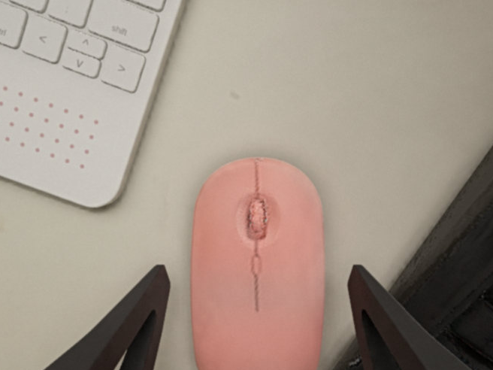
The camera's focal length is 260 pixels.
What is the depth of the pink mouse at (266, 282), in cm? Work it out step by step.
Real size: about 5.6 cm
Opposite edges: (190, 282), (325, 282)
Apparent size = 325 - 190 = 135 px
Depth = focal length * real size / apparent size = 260 * 5.6 / 135 = 10.8 cm
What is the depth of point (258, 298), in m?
0.10
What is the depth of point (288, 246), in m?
0.10
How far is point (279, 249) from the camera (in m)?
0.10
